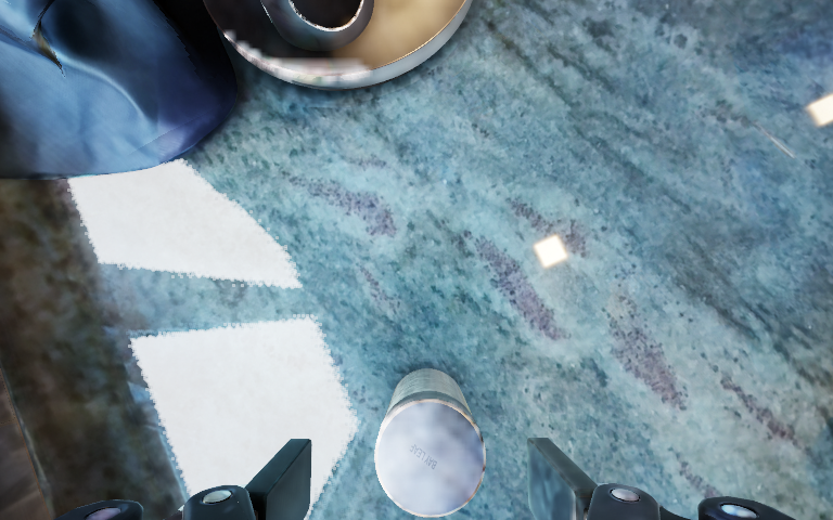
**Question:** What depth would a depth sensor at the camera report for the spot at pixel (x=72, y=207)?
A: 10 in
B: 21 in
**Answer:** A

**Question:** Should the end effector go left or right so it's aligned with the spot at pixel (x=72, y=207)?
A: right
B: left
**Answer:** B

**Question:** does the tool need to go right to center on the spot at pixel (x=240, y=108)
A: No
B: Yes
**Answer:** A

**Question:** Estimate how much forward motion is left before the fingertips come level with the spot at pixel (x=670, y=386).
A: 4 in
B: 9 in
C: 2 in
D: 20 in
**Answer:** A

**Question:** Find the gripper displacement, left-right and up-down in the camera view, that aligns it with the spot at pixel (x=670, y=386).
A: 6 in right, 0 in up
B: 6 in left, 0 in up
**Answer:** A

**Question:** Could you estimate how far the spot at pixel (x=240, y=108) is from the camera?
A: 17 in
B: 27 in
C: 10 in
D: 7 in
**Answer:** C

